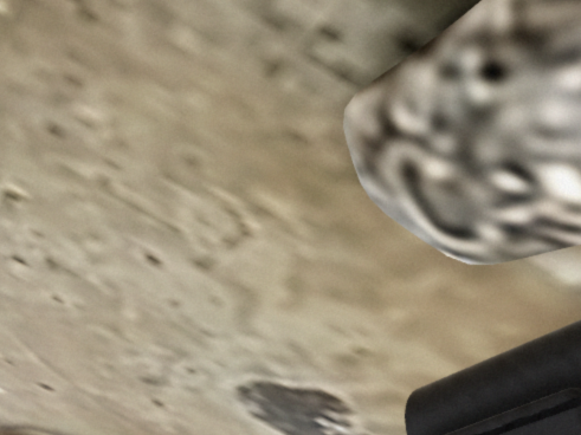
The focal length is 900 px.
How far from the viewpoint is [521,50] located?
0.254 feet

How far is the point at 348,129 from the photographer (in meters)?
0.094

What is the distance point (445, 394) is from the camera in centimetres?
10.4

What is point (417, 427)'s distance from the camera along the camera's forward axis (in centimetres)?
10.5

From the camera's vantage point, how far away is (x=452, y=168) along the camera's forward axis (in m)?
0.088

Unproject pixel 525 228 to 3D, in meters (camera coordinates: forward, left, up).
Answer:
(0.091, -0.023, -0.001)

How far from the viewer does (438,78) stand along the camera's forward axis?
0.084 metres

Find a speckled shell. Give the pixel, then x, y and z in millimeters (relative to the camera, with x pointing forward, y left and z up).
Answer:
(467, 158), at (86, -16, 6)

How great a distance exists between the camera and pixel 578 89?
0.077 meters

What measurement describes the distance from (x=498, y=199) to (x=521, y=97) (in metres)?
0.012

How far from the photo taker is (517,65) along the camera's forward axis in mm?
78

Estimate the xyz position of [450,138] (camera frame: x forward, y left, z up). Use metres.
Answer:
(0.086, -0.015, 0.007)
